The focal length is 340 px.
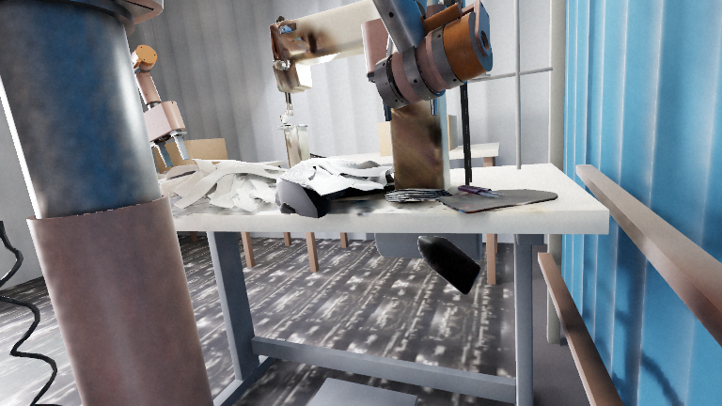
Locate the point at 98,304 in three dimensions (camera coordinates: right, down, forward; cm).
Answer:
(-36.2, 14.1, 46.7)

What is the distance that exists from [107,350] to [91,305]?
2.72 inches

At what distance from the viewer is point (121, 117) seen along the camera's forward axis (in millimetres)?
479

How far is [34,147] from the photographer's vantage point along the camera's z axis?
433mm

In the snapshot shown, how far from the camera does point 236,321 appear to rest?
1229 mm

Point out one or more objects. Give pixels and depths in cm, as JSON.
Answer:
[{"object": "dark grey flat sheet", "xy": [515, 196], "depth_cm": 58.2}, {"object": "black rounded slab", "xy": [442, 260], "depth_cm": 51.2}, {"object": "sewing machine", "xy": [317, 29], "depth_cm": 73.4}]

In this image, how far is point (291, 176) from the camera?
65.1 cm

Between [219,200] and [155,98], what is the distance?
0.51 m

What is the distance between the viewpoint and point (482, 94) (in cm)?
233.4

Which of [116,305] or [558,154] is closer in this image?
[116,305]

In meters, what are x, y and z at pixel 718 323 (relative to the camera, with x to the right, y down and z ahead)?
(0.303, 0.102, 0.287)

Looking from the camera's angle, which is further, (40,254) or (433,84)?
(40,254)

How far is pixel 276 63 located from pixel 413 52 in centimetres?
48.4

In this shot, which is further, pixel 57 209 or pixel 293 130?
pixel 293 130

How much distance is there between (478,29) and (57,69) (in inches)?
19.91

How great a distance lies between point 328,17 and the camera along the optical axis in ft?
2.36

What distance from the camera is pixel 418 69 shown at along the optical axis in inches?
14.46

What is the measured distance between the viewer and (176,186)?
2.735 ft
